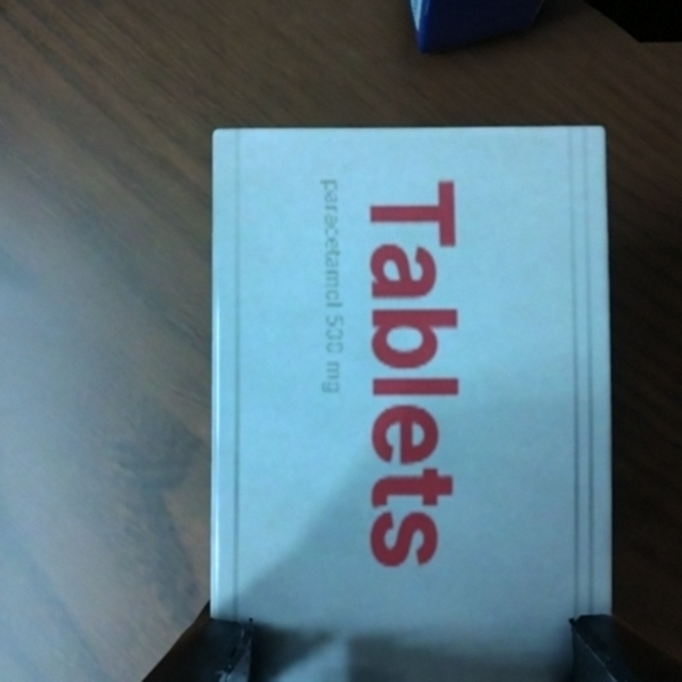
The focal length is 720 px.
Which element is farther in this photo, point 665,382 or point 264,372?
point 665,382

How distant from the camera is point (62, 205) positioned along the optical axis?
0.553 ft

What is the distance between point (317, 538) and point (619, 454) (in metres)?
0.100

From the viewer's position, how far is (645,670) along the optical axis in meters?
0.071

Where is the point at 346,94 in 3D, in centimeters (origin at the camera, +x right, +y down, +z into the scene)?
(0.1, -5.7, 16.6)

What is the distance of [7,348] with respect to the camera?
168 mm

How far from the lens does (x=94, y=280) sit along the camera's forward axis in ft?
0.551

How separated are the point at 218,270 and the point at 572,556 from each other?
0.055m

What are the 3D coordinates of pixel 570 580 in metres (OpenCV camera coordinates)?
(0.028, 0.029, 0.086)

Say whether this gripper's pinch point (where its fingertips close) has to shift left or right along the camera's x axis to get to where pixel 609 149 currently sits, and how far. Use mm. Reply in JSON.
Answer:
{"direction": "right", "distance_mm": 53}

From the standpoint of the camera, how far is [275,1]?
0.549ft

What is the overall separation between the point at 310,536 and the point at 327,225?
3.8 centimetres

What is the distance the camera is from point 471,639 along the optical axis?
0.086 m

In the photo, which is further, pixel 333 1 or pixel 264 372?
pixel 333 1

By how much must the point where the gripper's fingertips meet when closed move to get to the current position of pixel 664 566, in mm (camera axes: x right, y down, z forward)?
(64, 10, 58)

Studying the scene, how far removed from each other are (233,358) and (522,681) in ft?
0.170

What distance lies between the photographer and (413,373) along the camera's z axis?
86 mm

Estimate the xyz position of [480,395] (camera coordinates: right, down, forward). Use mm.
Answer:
(17, 7, 86)

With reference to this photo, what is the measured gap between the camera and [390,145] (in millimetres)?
88

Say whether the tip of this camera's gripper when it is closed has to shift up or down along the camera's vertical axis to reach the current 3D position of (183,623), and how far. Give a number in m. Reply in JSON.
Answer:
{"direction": "down", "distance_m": 0.025}

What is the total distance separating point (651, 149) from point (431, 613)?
124 mm

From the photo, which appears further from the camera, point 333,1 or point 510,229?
point 333,1

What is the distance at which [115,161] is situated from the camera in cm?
16.8

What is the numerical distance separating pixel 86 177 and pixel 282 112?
49mm

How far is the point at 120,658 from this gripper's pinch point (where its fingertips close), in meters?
0.093
